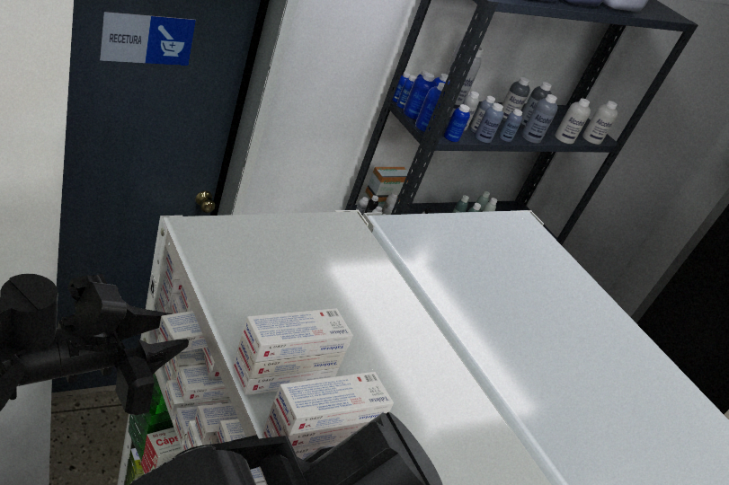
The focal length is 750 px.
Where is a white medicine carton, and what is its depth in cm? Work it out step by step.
Location: (276, 336)
Edges: (245, 340), (348, 328)
Span in the image = sqrt((348 - 245)^2 + (340 - 328)^2) = 104 px
Real span ≈ 11.2 cm
Depth = focal length * real span / span in the image = 750 * 11.2 / 104 = 80.8 cm
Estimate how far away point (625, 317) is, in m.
1.085
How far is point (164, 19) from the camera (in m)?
2.276
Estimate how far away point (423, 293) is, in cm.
101.6
